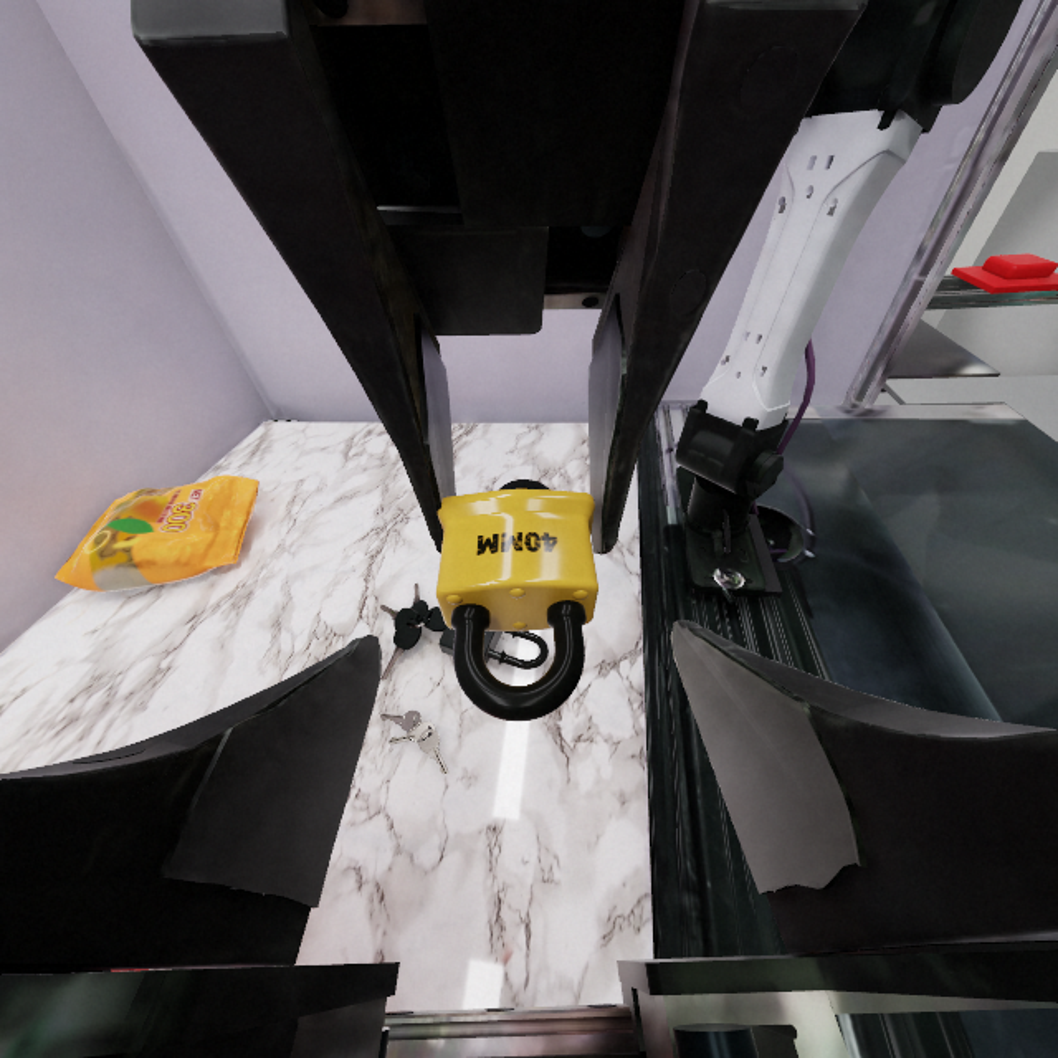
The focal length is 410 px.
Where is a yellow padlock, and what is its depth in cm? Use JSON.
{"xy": [495, 549], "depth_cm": 11.3}
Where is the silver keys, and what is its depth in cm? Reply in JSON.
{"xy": [428, 744], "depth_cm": 35.0}
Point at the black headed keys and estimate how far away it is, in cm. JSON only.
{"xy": [414, 615], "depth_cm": 42.5}
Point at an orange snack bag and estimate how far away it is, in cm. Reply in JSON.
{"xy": [161, 549], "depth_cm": 48.5}
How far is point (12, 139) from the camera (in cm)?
46.6
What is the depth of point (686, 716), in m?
0.349
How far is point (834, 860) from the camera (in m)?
0.071
